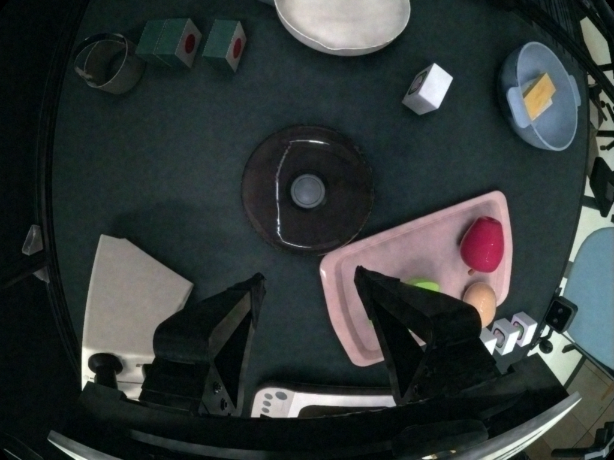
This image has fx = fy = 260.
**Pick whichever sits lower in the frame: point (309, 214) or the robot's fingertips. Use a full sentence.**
In the frame, the robot's fingertips appear lower than point (309, 214).

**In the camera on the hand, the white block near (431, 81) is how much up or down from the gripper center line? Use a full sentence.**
Aligning the fingers with the white block near (431, 81), as seen in the wrist camera, takes a vertical move of 12 cm up.

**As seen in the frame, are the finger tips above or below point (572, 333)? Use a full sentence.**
In the frame, the finger tips are above point (572, 333).

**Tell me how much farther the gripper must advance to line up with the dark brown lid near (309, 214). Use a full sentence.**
The approach-axis offset between the TCP and the dark brown lid is 7 cm.

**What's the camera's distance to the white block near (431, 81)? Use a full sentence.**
Relative to the camera, the white block near (431, 81) sits at a depth of 17 cm.

